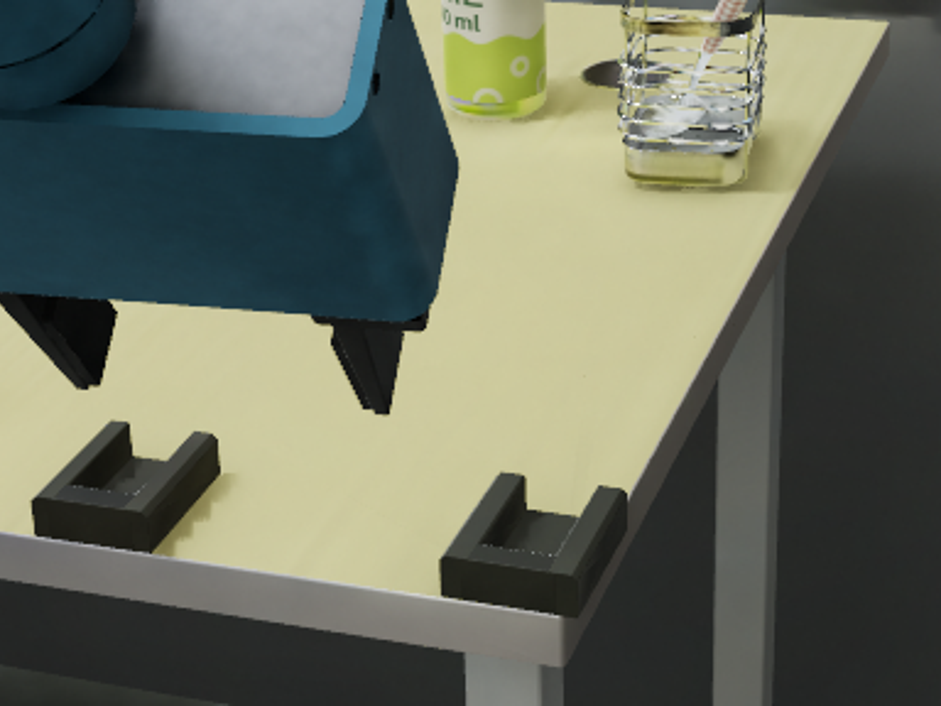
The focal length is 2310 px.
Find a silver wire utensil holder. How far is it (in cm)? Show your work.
Location: (731, 131)
Endpoints: (692, 17), (692, 185)
Size in pixels = 185 − 17 = 168 px
Actual size ≈ 10.0 cm
Depth = focal length × actual size ÷ size in pixels = 2310 × 10.0 ÷ 168 = 137.5 cm
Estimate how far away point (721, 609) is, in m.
1.740
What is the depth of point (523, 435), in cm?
107.3
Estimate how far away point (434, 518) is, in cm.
100.7
